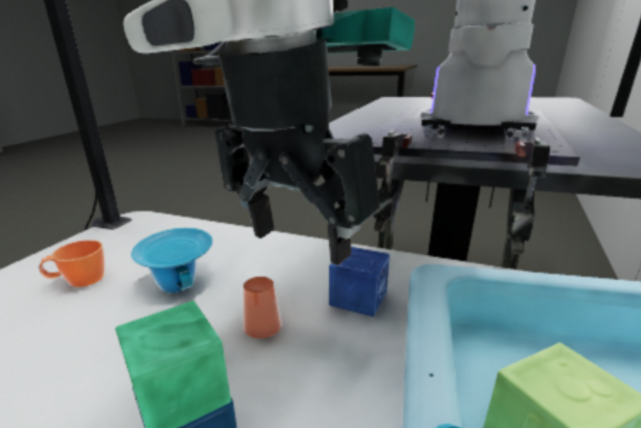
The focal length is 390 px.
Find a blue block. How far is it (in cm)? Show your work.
Position in the image: (365, 294)
Opposite edges: (352, 310), (363, 248)
Apparent size = sqrt((363 - 352)^2 + (310 - 248)^2) = 63 px
Actual size ≈ 7.4 cm
Distance from the camera = focal length * actual size / apparent size = 390 * 7.4 / 63 = 45.8 cm
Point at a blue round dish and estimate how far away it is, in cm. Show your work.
Position in the image: (154, 253)
Opposite edges: (132, 248), (209, 248)
Apparent size = 209 - 132 = 77 px
Actual size ≈ 9.5 cm
Distance from the camera = focal length * actual size / apparent size = 390 * 9.5 / 77 = 48.1 cm
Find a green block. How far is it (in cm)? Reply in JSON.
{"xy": [549, 414], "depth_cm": 20.2}
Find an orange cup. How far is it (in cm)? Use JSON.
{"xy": [87, 258], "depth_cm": 48.5}
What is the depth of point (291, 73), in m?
0.245
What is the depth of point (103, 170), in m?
0.643
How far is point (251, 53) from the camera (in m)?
0.246
